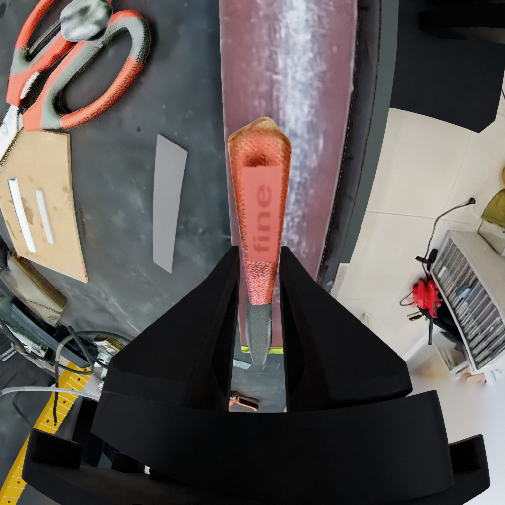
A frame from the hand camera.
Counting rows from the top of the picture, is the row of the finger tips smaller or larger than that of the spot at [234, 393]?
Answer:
The row number is smaller for the finger tips.
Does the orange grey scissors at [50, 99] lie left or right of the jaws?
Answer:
The orange grey scissors at [50, 99]? left.
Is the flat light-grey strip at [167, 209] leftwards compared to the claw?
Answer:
Yes.
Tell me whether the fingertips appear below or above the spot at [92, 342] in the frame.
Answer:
In the frame, the fingertips are above the spot at [92, 342].
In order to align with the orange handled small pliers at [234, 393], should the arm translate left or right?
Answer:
Left!
